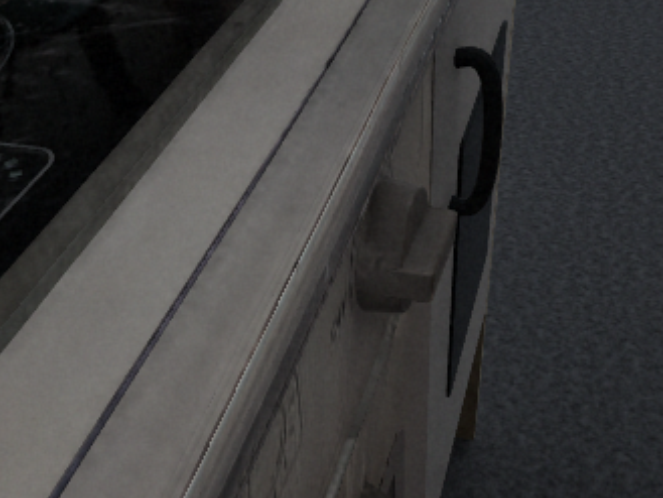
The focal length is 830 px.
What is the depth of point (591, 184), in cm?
120.7
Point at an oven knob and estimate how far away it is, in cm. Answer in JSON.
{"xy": [389, 238], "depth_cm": 23.8}
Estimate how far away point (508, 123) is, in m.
1.344
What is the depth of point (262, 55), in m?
0.228
